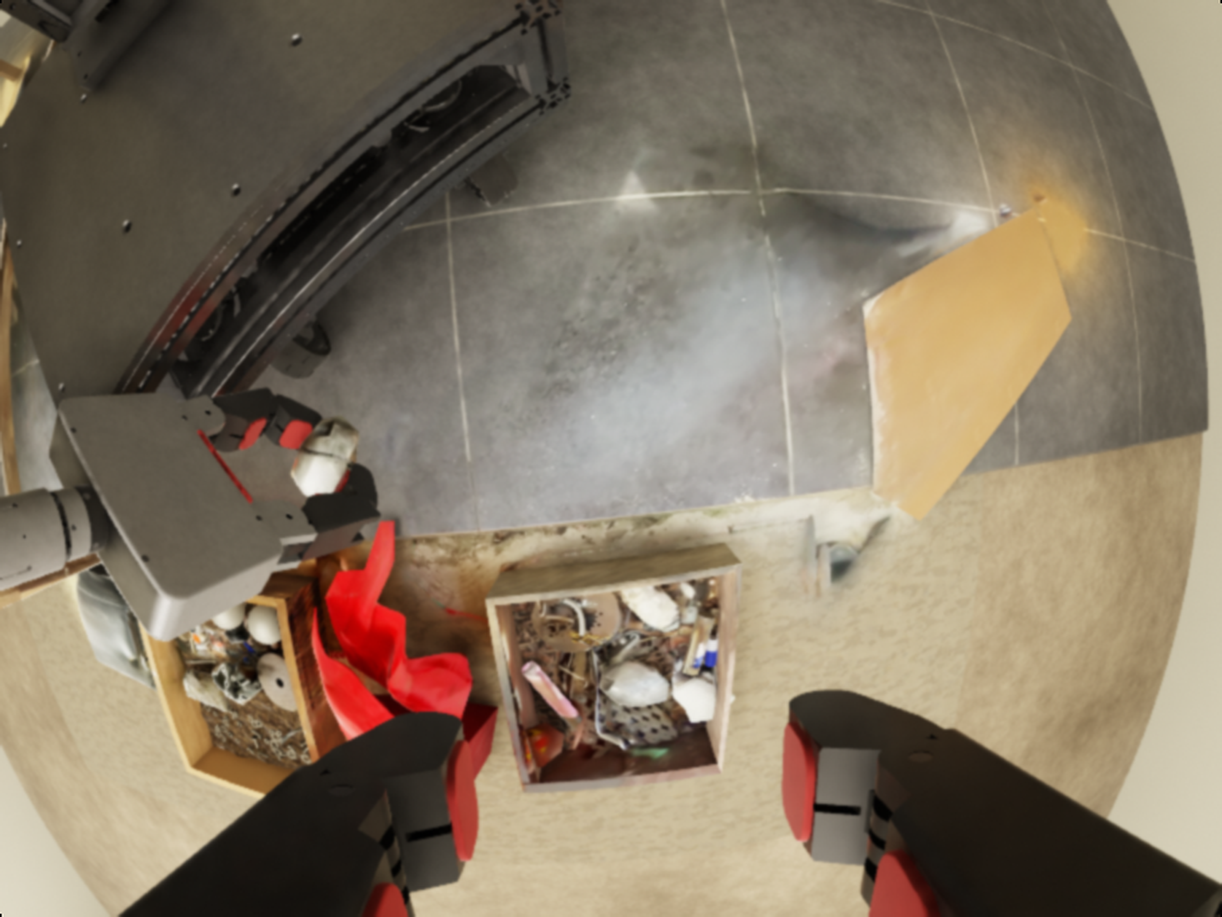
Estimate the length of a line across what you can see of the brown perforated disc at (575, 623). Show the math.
Physical span: about 11.9 cm
Edges: (534, 629), (622, 618)
Apparent span = sqrt((622 - 534)^2 + (629 - 618)^2) = 89 px
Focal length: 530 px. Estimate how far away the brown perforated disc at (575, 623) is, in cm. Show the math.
Distance from the camera = focal length * physical span / apparent span = 530 * 11.9 / 89 = 70.9 cm
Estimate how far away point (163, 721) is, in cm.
74.5
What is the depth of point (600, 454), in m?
0.675
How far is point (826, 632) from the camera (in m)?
0.732
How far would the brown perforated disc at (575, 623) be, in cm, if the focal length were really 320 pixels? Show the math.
Distance from the camera = focal length * physical span / apparent span = 320 * 11.9 / 89 = 42.8 cm
